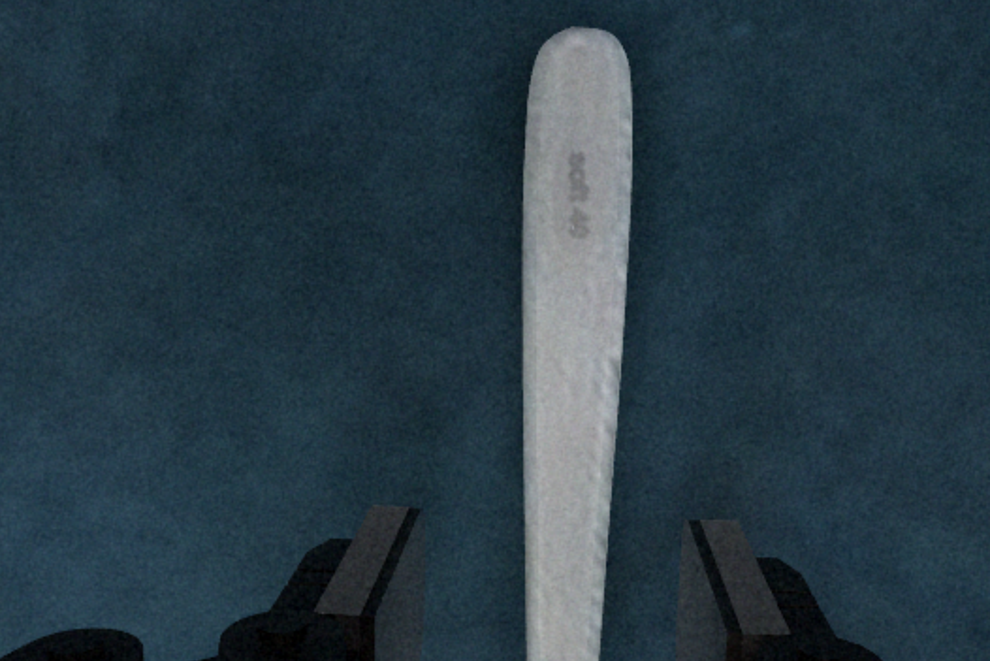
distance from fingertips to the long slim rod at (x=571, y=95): 7 cm.
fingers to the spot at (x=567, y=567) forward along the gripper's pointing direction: 2 cm.
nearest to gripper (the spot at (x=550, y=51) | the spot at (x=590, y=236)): The spot at (x=590, y=236).
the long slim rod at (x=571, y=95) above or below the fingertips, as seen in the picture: Above.
